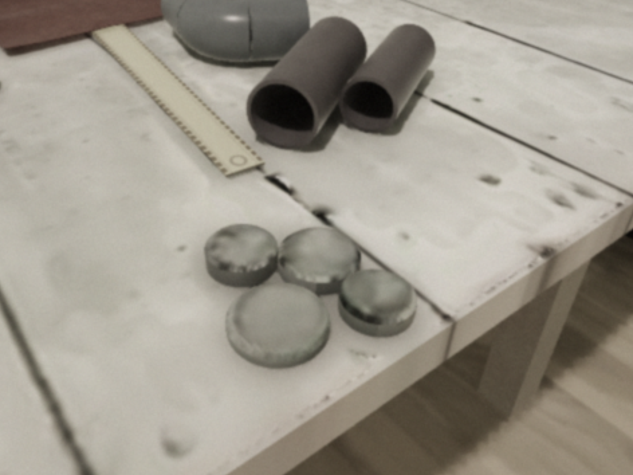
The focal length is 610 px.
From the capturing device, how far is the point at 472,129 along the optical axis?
9.81 inches

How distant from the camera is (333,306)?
169 mm

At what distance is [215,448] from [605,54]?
283 mm

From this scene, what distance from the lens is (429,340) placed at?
162 mm

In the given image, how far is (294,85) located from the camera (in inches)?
8.39

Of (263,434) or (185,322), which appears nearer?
(263,434)

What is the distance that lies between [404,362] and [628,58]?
0.772 ft

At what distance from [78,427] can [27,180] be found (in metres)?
0.109

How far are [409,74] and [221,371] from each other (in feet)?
0.490

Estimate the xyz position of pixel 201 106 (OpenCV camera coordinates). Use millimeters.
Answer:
(-49, -56, 252)

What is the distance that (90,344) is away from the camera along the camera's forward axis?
0.155 m

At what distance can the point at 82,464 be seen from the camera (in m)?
0.130

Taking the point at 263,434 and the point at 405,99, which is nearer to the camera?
the point at 263,434

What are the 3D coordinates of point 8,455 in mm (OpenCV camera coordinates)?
(-67, 47, 130)

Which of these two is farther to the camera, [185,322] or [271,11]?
[271,11]

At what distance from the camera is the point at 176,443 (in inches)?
5.31

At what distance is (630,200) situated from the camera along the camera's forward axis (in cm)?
21.4

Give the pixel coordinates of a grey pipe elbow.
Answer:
(284, 24)
